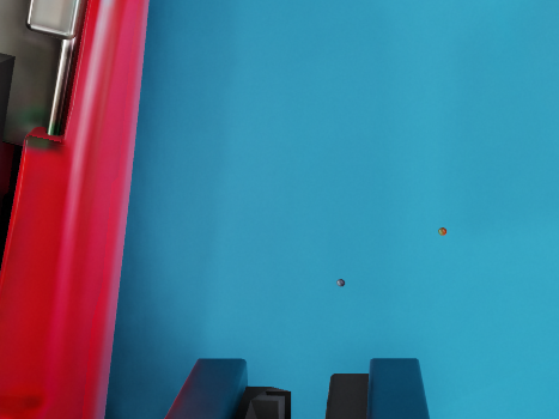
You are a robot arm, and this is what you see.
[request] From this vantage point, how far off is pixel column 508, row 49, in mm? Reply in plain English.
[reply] The range from the camera to pixel column 508, row 49 is 103 millimeters.
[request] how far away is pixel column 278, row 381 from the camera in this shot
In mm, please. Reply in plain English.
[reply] The camera is separated from pixel column 278, row 381 by 116 millimeters.
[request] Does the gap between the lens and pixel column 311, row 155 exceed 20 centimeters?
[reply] No
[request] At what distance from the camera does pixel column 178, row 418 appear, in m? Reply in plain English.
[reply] From where the picture was taken, pixel column 178, row 418 is about 0.070 meters away.
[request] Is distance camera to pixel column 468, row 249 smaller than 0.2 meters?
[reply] Yes
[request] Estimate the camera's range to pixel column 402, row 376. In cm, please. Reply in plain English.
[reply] Seen from the camera, pixel column 402, row 376 lies at a depth of 7.5 centimeters.
